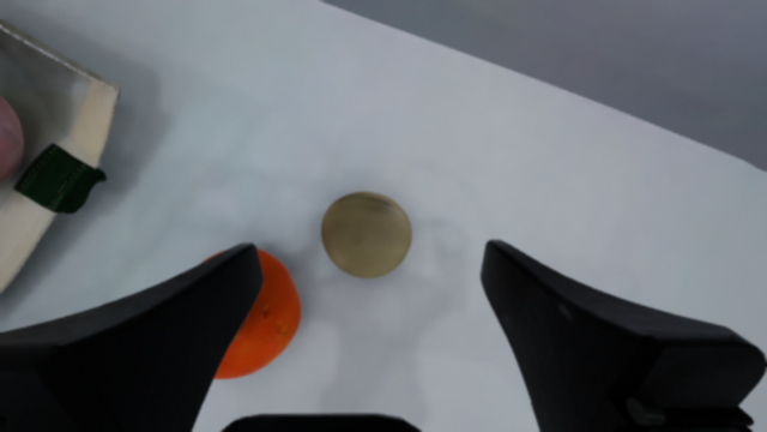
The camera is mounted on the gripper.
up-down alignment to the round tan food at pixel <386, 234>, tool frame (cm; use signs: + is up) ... -2.5
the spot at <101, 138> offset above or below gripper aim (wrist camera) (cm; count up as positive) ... +3.8
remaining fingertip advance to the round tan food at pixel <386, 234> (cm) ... 7.0
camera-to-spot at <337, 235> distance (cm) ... 19.7
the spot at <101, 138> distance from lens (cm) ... 19.1
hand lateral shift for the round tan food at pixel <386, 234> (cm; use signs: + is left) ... -0.7
